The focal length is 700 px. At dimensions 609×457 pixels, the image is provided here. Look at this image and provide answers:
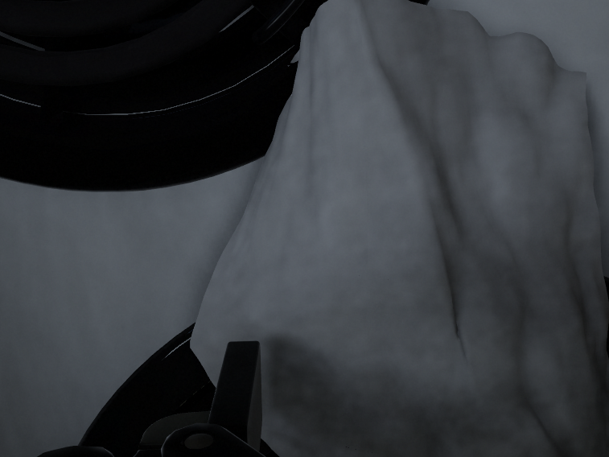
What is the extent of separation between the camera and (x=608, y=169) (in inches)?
7.55

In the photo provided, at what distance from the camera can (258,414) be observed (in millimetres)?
149

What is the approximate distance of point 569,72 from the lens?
0.184 meters

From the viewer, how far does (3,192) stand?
7.42 inches

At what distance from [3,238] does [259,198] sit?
0.241ft

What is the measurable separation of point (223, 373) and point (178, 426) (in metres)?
0.017

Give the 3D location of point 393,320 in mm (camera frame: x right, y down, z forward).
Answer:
(20, 20, 153)

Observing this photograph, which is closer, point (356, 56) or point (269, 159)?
point (356, 56)

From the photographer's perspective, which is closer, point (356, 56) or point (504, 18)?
point (356, 56)

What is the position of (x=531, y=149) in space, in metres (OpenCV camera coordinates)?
(0.053, -0.019, 0.165)

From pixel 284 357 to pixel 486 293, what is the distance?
51mm

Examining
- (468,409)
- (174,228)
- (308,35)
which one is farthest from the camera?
(174,228)

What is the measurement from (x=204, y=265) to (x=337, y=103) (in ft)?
0.210

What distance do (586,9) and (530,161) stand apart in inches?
1.91

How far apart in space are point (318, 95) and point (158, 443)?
0.086 m

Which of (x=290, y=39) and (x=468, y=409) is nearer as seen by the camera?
(x=468, y=409)

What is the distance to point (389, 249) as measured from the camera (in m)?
0.151

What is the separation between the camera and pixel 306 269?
160mm

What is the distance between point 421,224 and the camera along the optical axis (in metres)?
0.148

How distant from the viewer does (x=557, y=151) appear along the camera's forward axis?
0.168m

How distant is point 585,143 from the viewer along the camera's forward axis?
0.561ft

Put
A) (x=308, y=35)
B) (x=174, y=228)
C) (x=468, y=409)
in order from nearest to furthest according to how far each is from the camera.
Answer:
(x=468, y=409) < (x=308, y=35) < (x=174, y=228)

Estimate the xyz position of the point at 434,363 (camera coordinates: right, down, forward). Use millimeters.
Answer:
(28, 29, 151)
